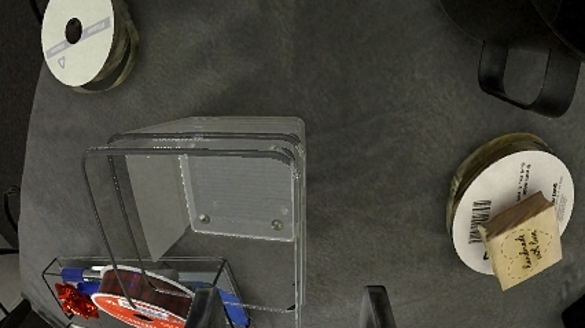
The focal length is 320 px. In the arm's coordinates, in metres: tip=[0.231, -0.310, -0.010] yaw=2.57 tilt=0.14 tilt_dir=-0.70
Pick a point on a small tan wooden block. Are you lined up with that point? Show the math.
Small tan wooden block: at (522, 228)
Going straight down, the gripper lands at: (298, 270)
Offset right in the image ≈ 0.128 m
Offset up in the image ≈ -0.007 m (measured parallel to the ground, though from here the point appears above the landing spot)
Image right, in the arm's axes = (cos(yaw), sin(yaw)) = (cos(2.57), sin(2.57)) = (-0.841, 0.541)
Image up, in the arm's axes = (-sin(yaw), cos(yaw)) = (-0.541, -0.841)
Move = offset right × image right + offset up × image up = 0.128 × (-0.841, 0.541) + (-0.007) × (-0.541, -0.841) = (-0.104, 0.075) m
Goal = tip + move = (0.231, -0.310) + (-0.104, 0.075) = (0.127, -0.235) m
Length of the move = √((-0.104)² + 0.075²) = 0.128 m
Lined up (within 0.02 m)? 0.128 ≥ 0.02, so no
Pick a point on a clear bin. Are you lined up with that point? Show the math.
Clear bin: at (236, 232)
Going straight down, the gripper lands at: (298, 270)
Offset right in the image ≈ -0.053 m
Offset up in the image ≈ -0.034 m (measured parallel to the ground, though from here the point appears above the landing spot)
Image right, in the arm's axes = (cos(yaw), sin(yaw)) = (cos(2.57), sin(2.57)) = (-0.841, 0.541)
Image up, in the arm's axes = (-sin(yaw), cos(yaw)) = (-0.541, -0.841)
Move = offset right × image right + offset up × image up = -0.053 × (-0.841, 0.541) + (-0.034) × (-0.541, -0.841) = (0.063, 0.000) m
Goal = tip + move = (0.231, -0.310) + (0.063, 0.000) = (0.294, -0.310) m
Length of the move = √(0.063² + 0.000²) = 0.063 m
Lined up (within 0.02 m)? 0.063 ≥ 0.02, so no
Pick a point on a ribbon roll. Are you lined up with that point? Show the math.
Ribbon roll: at (95, 25)
Going straight down, the gripper lands at: (298, 270)
Offset right in the image ≈ -0.149 m
Offset up in the image ≈ 0.112 m
Image right, in the arm's axes = (cos(yaw), sin(yaw)) = (cos(2.57), sin(2.57)) = (-0.841, 0.541)
Image up, in the arm's axes = (-sin(yaw), cos(yaw)) = (-0.541, -0.841)
Move = offset right × image right + offset up × image up = -0.149 × (-0.841, 0.541) + 0.112 × (-0.541, -0.841) = (0.065, -0.175) m
Goal = tip + move = (0.231, -0.310) + (0.065, -0.175) = (0.296, -0.485) m
Length of the move = √(0.065² + (-0.175)²) = 0.187 m
Lined up (within 0.02 m)? 0.187 ≥ 0.02, so no
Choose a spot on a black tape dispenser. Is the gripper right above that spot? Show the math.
Black tape dispenser: at (581, 324)
Going straight down, the gripper lands at: (298, 270)
Offset right in the image ≈ 0.271 m
Offset up in the image ≈ -0.128 m
Image right, in the arm's axes = (cos(yaw), sin(yaw)) = (cos(2.57), sin(2.57)) = (-0.841, 0.541)
Image up, in the arm's axes = (-sin(yaw), cos(yaw)) = (-0.541, -0.841)
Move = offset right × image right + offset up × image up = 0.271 × (-0.841, 0.541) + (-0.128) × (-0.541, -0.841) = (-0.159, 0.254) m
Goal = tip + move = (0.231, -0.310) + (-0.159, 0.254) = (0.072, -0.056) m
Length of the move = √((-0.159)² + 0.254²) = 0.300 m
Lined up (within 0.02 m)? 0.300 ≥ 0.02, so no
